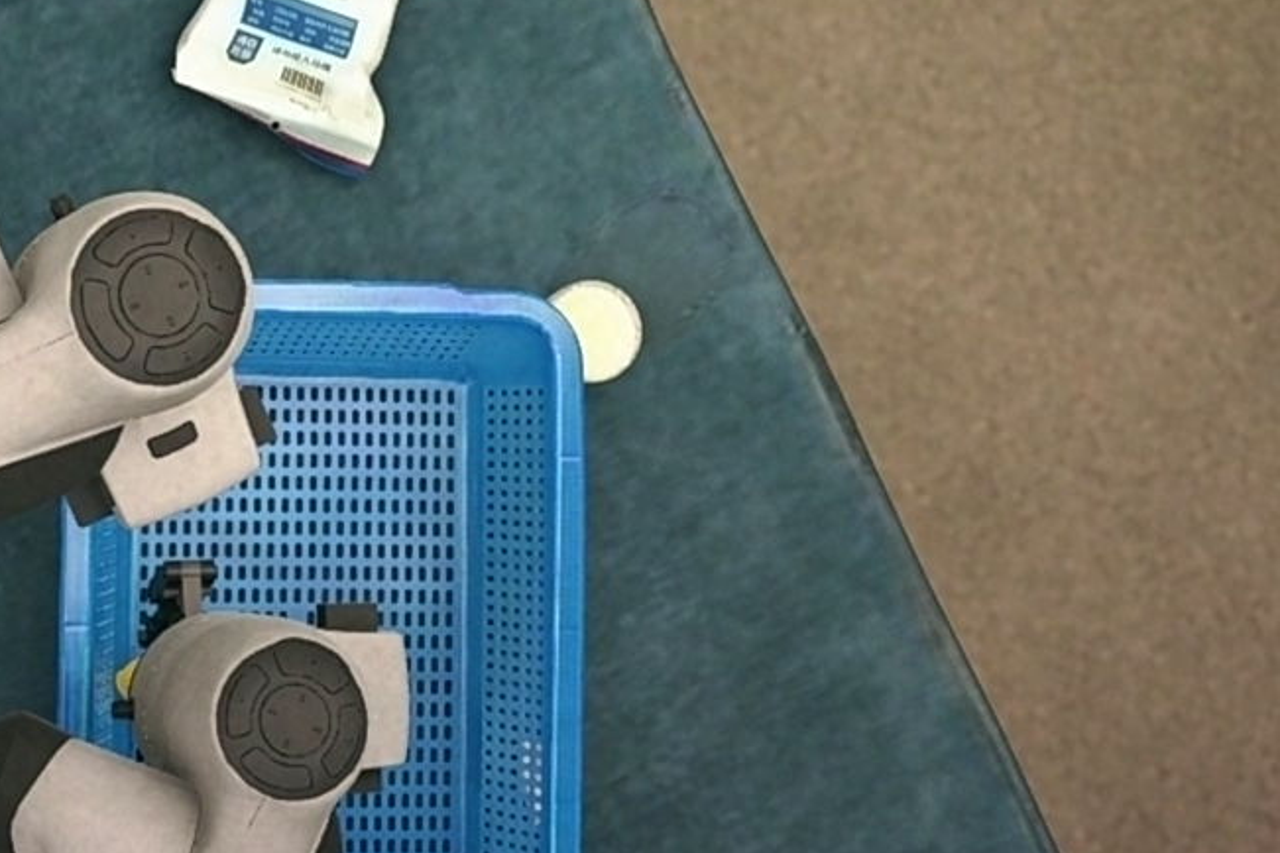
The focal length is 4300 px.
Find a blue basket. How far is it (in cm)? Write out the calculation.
Pixel: (529, 346)
Edge pixels: (61, 571), (583, 580)
Apparent size = sqrt((583 - 61)**2 + (580 - 571)**2) = 522 px
Actual size ~ 26.6 cm
Depth = focal length * actual size / apparent size = 4300 * 26.6 / 522 = 219.1 cm
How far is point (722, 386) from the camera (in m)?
2.328
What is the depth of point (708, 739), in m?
2.310
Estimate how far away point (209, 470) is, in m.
1.785
